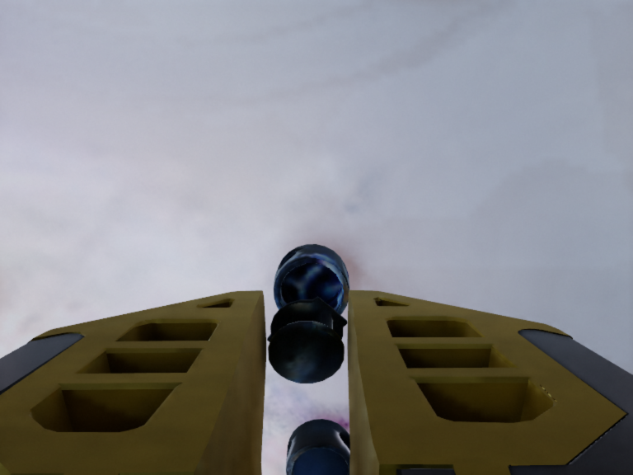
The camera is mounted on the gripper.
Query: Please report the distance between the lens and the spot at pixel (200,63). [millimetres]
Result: 120 millimeters
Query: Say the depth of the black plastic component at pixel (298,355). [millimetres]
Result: 97 millimeters
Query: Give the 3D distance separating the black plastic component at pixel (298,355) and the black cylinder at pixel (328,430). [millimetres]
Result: 48 millimeters
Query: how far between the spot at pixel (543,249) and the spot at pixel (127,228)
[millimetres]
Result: 94 millimeters
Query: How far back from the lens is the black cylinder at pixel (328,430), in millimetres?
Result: 137 millimeters
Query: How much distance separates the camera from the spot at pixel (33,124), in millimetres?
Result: 123 millimeters
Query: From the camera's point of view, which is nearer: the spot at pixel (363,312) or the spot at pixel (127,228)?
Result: the spot at pixel (363,312)
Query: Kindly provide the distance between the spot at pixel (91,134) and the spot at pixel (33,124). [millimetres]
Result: 12 millimeters
